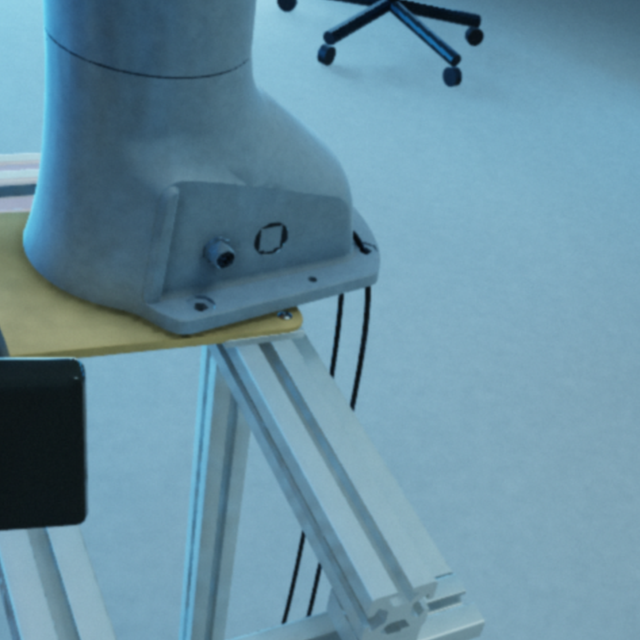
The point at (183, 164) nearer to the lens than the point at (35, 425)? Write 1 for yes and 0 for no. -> 0
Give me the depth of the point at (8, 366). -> about 270 millimeters
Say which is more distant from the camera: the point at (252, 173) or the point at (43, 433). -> the point at (252, 173)
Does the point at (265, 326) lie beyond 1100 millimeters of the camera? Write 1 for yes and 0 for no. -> 0
